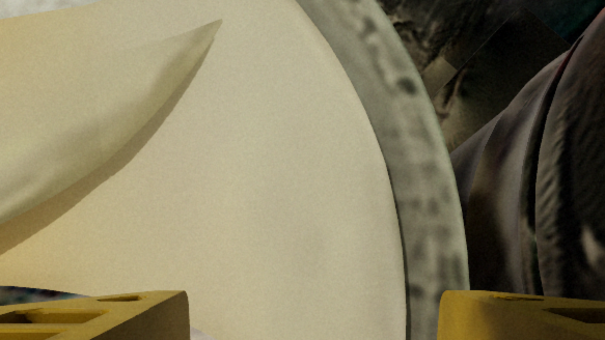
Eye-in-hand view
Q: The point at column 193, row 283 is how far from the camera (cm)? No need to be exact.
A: 17cm
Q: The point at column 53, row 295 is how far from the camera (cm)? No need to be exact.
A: 16cm
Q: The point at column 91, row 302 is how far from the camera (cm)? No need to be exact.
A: 7cm
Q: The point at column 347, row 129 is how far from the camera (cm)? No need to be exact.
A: 18cm
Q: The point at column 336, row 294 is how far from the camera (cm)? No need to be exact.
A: 17cm
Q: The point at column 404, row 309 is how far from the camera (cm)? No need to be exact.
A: 17cm
